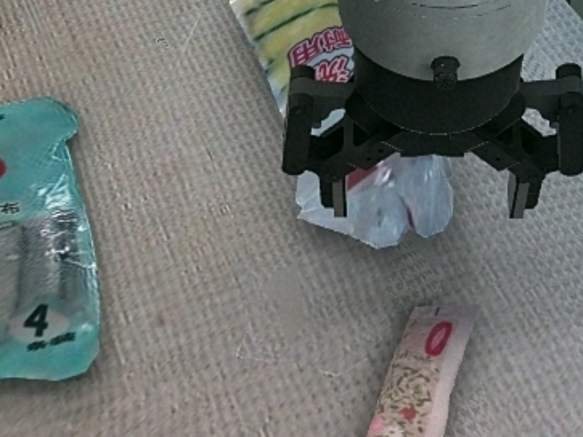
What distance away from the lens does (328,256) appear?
0.89 m

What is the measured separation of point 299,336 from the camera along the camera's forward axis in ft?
2.76

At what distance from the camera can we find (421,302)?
857mm

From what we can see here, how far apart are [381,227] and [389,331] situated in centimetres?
7.0

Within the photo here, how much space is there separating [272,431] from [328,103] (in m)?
0.28

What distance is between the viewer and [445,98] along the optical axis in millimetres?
531

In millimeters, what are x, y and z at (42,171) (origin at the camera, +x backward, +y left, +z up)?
(-923, 184, 35)

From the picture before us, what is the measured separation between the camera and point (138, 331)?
84.8 centimetres

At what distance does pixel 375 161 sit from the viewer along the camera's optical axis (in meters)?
0.61

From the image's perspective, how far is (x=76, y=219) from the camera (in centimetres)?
88.8

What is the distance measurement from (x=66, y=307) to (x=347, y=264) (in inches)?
7.75

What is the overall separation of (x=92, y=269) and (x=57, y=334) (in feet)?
0.20

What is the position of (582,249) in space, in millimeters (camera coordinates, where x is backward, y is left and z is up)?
(-883, -203, -22)

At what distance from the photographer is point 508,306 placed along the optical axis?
0.85 m

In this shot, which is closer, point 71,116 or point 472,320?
point 472,320

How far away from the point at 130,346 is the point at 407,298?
0.19 meters

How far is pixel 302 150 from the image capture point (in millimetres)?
612

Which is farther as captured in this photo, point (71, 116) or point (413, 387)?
point (71, 116)

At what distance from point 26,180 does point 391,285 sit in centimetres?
27.8

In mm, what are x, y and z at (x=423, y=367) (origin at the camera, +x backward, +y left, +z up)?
(-801, -84, -94)
